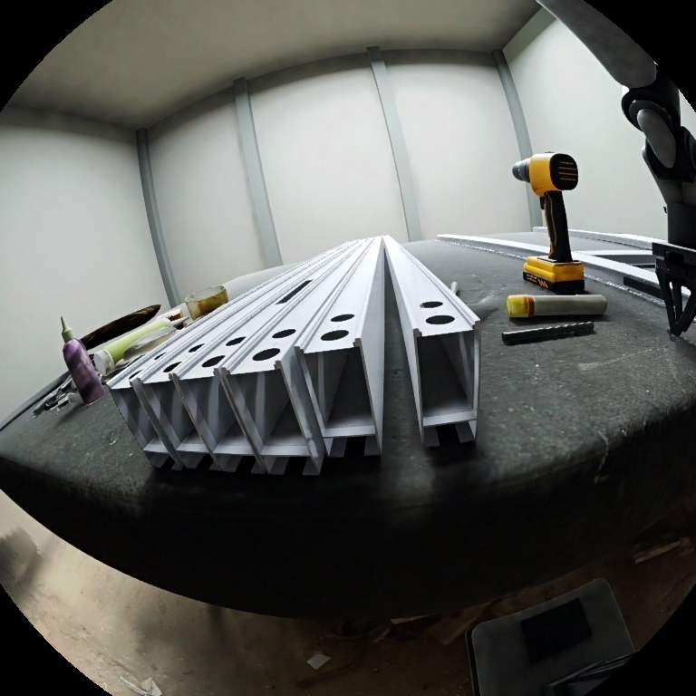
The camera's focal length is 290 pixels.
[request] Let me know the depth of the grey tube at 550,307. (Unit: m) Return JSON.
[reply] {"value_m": 0.304}
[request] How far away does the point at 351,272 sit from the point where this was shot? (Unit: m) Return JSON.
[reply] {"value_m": 0.374}
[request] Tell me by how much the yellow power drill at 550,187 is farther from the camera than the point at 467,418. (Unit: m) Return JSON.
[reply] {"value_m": 0.179}
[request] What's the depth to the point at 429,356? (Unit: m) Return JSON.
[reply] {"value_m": 0.245}
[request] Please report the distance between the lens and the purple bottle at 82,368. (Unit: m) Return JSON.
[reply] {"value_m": 0.321}
